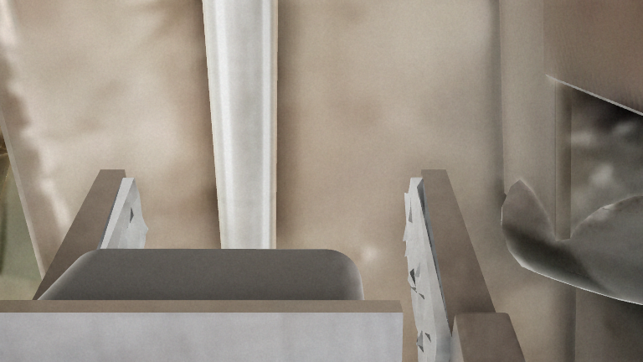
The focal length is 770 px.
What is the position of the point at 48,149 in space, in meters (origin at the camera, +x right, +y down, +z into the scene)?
(-0.053, -0.006, 0.149)

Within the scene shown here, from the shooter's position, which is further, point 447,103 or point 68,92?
point 447,103

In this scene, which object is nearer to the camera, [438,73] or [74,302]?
[74,302]

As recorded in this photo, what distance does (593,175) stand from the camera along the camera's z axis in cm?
14.1

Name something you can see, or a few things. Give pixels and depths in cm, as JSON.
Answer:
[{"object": "silver metal rod", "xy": [238, 102], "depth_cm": 14.2}]

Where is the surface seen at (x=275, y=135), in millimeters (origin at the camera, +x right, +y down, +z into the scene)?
(-9, -9, 149)

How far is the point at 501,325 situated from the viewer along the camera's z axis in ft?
0.331

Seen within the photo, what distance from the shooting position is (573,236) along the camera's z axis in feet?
0.474

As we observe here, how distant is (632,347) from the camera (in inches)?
6.63

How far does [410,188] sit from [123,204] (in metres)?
0.050

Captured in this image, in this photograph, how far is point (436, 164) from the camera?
0.173 m

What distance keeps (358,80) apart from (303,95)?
0.012 m

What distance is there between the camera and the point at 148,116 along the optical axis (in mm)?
152

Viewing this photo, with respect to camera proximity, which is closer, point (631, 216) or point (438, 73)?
point (631, 216)

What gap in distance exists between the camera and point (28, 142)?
14.8 centimetres

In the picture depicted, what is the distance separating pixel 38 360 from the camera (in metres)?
0.046

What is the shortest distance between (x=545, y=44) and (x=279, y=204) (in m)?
0.064

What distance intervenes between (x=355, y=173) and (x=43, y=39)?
69 millimetres
